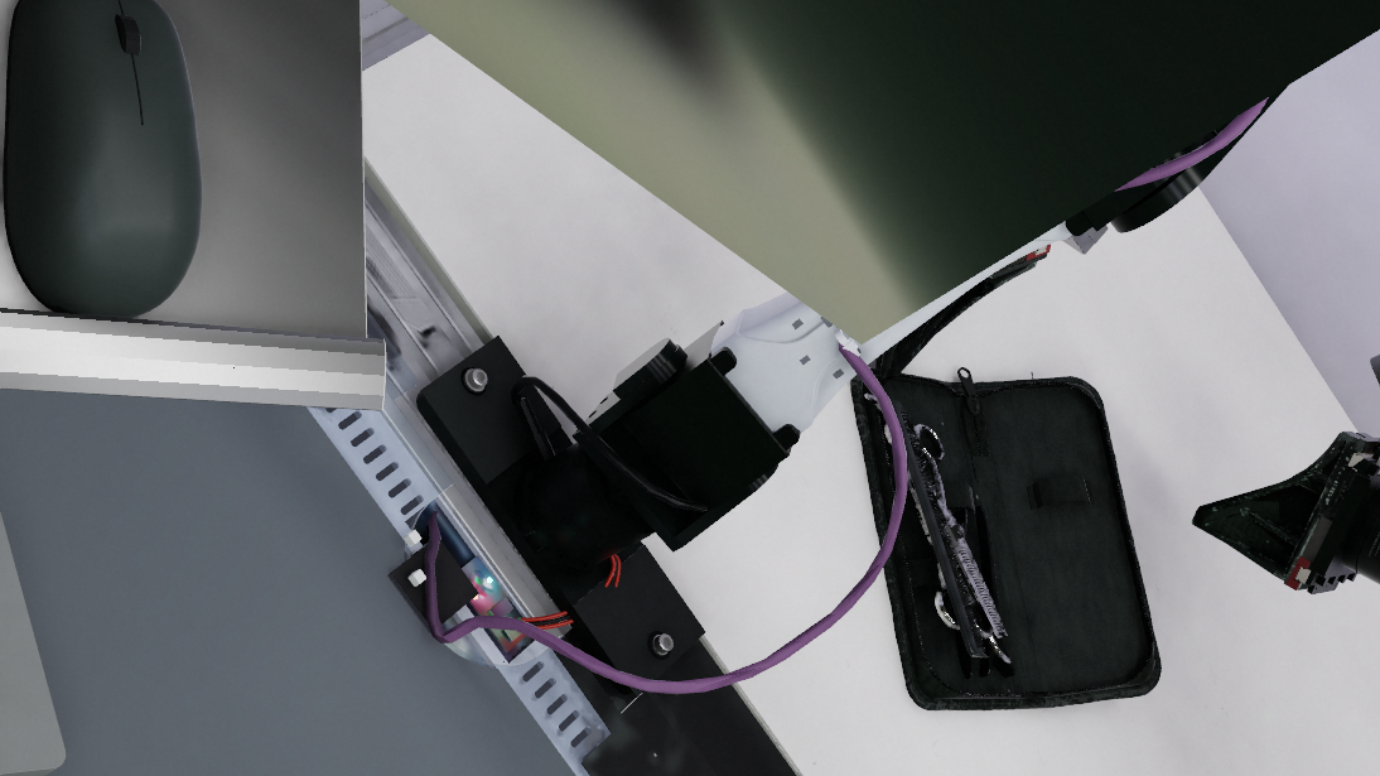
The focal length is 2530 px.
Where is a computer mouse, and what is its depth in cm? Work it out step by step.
Location: (92, 53)
Edges: (4, 148), (198, 148)
Size in pixels = 198 - 4 = 194 px
True size ~ 6.0 cm
Depth = focal length * true size / size in pixels = 2530 * 6.0 / 194 = 78.2 cm
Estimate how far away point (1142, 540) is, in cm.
174.8
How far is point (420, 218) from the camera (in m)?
1.40
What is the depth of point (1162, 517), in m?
1.77
